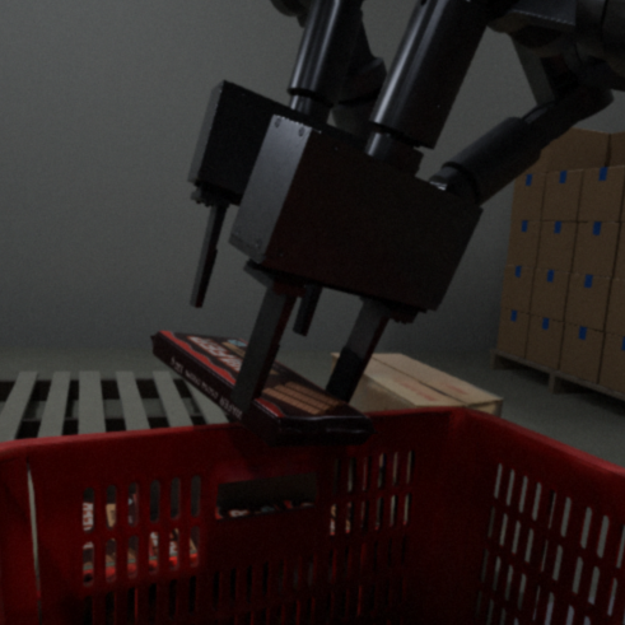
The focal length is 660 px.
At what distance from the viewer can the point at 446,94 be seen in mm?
411

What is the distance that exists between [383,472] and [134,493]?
32.1cm

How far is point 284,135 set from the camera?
0.390m

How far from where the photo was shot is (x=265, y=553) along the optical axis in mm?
533

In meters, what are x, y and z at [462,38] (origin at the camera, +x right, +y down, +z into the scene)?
(0.091, -0.165, 0.401)

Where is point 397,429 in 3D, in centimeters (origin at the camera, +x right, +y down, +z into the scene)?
(7.6, 10.5, 58.0)

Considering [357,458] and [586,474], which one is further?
[357,458]

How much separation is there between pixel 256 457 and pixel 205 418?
70.80 inches

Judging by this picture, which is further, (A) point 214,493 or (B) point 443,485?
(B) point 443,485

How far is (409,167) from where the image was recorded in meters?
0.424

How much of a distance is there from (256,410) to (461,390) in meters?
0.874

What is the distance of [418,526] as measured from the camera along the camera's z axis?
1.969 ft

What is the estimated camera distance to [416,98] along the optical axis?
40.7cm

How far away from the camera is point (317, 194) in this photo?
39.0cm

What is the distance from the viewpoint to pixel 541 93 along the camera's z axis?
0.914m

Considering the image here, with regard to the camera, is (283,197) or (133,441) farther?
(133,441)

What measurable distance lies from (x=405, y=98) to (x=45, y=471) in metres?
0.341
